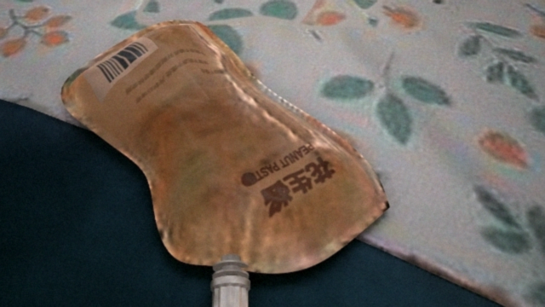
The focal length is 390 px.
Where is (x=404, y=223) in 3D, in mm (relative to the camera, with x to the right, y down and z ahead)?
(66, 35, 193)

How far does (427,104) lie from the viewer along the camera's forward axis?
240 mm

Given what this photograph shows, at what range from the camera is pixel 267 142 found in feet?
0.638

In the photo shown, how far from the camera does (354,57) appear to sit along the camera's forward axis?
267 millimetres

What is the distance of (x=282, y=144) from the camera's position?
19.5cm

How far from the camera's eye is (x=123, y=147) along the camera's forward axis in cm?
21.4

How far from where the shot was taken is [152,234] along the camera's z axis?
0.194 metres

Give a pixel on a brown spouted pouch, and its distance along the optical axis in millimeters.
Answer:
[219, 194], 175 millimeters

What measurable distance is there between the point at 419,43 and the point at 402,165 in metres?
0.109

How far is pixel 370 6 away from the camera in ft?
0.992

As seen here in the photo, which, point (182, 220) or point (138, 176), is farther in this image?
point (138, 176)

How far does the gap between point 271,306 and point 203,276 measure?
34mm

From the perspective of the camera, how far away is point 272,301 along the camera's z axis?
0.568 feet

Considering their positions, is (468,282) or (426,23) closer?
(468,282)

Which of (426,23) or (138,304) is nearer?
(138,304)

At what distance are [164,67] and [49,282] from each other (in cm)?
12.4

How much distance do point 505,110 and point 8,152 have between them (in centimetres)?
29.8

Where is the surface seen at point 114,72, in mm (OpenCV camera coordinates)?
(-92, -47, 225)
